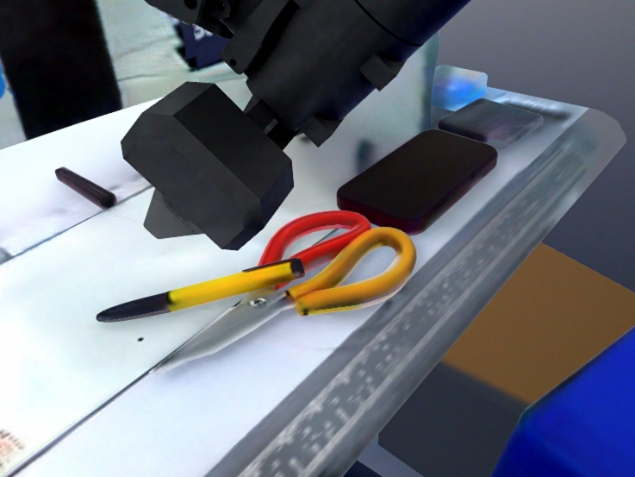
(1) What's the z-distance of the black case @ x=407, y=176 from the camera? Answer in inches. No need to be exact.
Solution: 20
(2) What's the range from the camera to the spot at x=9, y=428? Answer in inches. No need to be exact.
Solution: 13
(3) Find the depth of the spot at x=594, y=301. Answer in inches. No need to be exact.
Solution: 39
